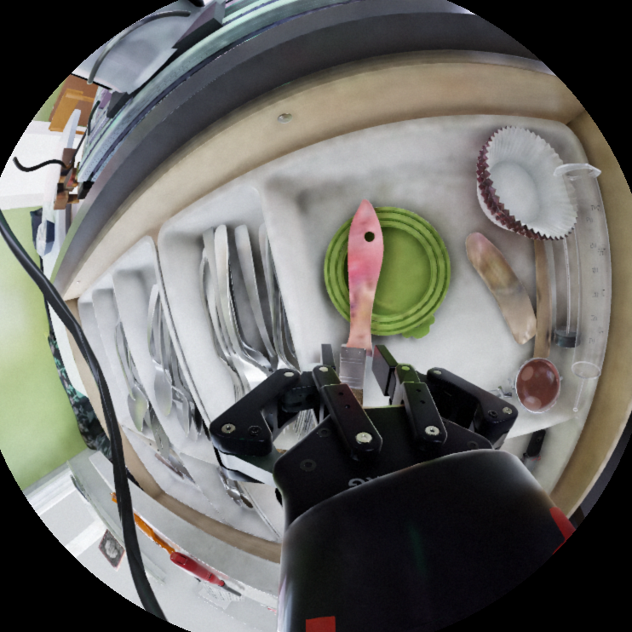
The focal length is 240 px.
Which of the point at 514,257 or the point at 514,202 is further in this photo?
the point at 514,257

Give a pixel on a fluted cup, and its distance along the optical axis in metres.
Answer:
[531, 200], 0.101 metres

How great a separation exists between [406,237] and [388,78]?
0.11 metres

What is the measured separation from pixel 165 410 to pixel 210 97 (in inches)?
13.02

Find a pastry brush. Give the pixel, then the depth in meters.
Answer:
(361, 274), 0.161 meters

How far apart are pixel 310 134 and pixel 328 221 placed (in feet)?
0.23

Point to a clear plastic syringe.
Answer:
(577, 337)

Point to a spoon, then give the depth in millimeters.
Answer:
(186,416), 265 millimeters

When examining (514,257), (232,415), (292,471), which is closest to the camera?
(292,471)

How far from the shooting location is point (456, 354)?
165 mm

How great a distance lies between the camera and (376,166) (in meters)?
0.14

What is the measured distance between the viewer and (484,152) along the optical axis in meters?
0.09

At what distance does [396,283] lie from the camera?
0.17 metres

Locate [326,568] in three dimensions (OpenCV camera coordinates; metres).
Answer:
(0.002, 0.043, 0.023)

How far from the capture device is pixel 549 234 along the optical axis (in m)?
0.09

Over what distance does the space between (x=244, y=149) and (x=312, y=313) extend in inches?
4.88

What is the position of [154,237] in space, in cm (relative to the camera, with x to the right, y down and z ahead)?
(-18.1, -8.8, 21.0)

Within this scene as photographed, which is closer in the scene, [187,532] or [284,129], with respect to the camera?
[284,129]

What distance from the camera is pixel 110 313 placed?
296 millimetres

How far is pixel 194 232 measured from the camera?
0.20m

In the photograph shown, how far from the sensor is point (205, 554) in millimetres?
144
